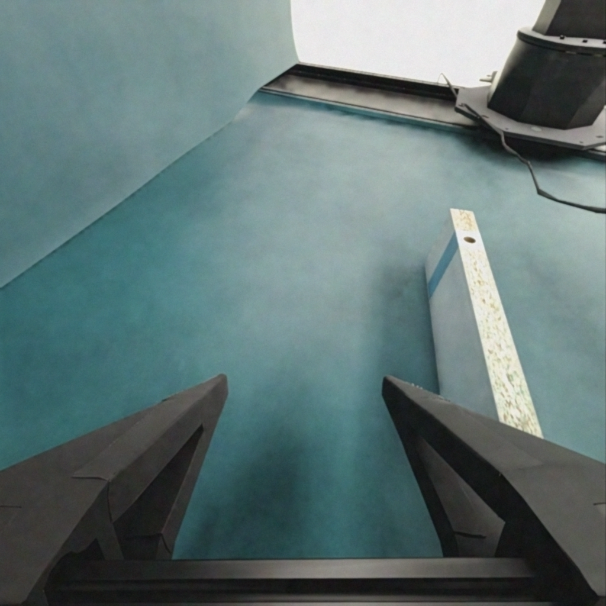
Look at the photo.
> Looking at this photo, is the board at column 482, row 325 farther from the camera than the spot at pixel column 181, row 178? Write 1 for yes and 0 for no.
0
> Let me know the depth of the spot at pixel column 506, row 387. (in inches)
5.3 inches
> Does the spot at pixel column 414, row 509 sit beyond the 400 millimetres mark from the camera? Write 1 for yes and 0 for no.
0
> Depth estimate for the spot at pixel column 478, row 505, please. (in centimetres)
9.9 centimetres
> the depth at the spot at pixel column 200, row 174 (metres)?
0.343 metres
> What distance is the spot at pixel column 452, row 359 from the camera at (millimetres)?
180 millimetres
